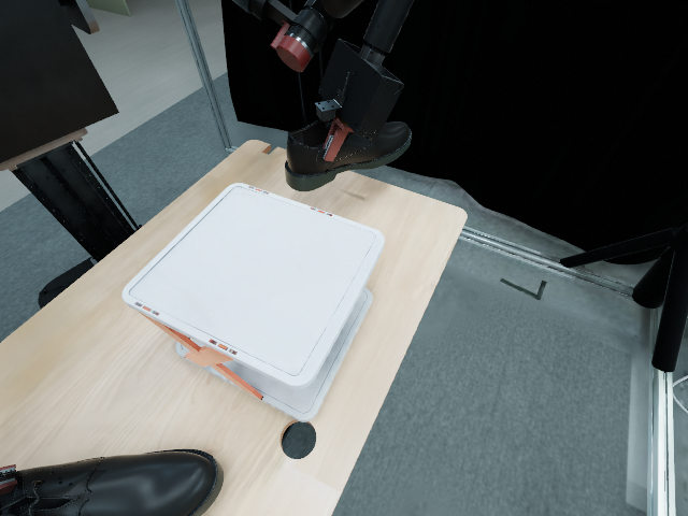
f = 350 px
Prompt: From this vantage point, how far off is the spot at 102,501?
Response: 37.2 cm

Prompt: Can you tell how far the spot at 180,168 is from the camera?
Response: 201.7 cm

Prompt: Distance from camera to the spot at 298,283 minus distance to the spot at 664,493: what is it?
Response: -55.8 cm

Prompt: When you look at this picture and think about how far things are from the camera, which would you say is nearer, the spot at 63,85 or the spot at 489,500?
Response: the spot at 63,85

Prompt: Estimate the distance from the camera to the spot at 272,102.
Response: 202.6 cm

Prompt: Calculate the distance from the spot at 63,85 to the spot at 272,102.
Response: 155.3 cm

